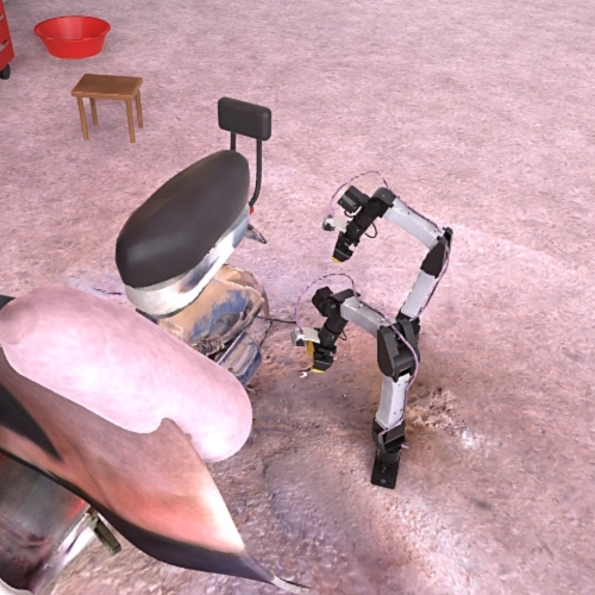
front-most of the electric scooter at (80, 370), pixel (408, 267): The electric scooter at (80, 370)
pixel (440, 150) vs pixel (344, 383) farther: Pixel (440, 150)
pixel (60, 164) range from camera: 3.23 m
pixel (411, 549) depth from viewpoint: 1.74 m
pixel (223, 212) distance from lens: 1.69 m
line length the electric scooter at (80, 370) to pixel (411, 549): 1.23 m
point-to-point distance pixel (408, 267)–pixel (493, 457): 0.94 m
